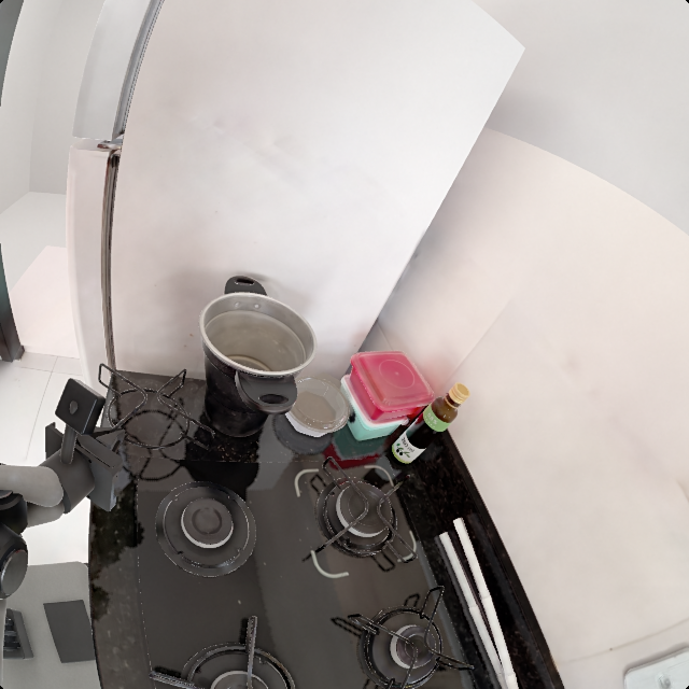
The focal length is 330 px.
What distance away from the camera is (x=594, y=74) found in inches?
12.92

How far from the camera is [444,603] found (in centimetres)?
42.4

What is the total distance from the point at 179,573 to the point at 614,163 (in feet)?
2.772

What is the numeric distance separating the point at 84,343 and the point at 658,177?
1021 millimetres

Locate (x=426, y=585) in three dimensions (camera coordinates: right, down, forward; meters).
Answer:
(0.136, 0.397, 0.440)

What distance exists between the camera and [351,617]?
1.117 ft

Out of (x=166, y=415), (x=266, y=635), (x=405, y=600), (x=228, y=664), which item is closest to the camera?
(x=228, y=664)

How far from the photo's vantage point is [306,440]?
58.5cm

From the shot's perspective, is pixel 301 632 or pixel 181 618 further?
pixel 301 632

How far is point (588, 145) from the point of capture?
37.2cm

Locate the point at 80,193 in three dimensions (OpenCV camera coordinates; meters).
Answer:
(-0.397, -0.227, 0.355)

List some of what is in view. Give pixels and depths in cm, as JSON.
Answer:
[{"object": "black metal grate", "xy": [210, 443], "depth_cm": 43.3}, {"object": "white fridge door", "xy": [87, 275], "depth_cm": 44.7}, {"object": "dark olive oil bottle", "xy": [413, 446], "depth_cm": 58.7}]

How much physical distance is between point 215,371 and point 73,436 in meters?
0.210

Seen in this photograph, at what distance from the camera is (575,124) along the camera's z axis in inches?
15.24

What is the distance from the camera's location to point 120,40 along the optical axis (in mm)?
230

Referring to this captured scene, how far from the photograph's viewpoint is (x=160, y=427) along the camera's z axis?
475 mm

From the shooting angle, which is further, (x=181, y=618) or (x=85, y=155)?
(x=85, y=155)

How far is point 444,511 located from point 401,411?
0.690 feet
